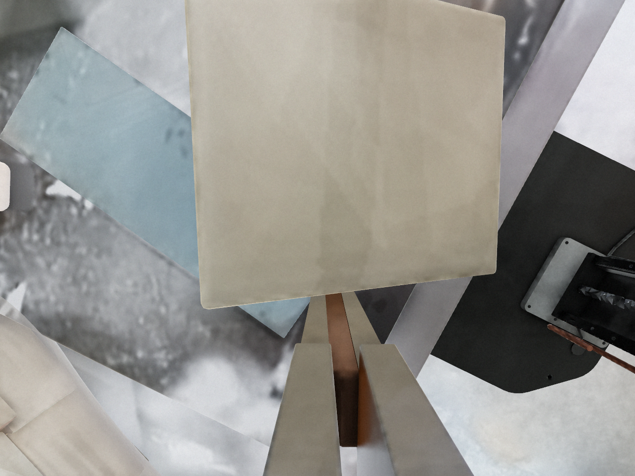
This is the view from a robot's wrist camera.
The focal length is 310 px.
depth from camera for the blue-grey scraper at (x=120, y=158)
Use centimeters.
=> Approximately 17.4 centimeters.
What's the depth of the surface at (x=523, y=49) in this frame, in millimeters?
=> Approximately 162 millimeters.
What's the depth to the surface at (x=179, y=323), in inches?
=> Approximately 7.3 inches.
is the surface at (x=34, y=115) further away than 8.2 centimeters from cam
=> Yes.
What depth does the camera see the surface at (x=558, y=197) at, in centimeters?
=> Approximately 63.7 centimeters.
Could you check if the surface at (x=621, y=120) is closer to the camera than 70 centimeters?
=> No.
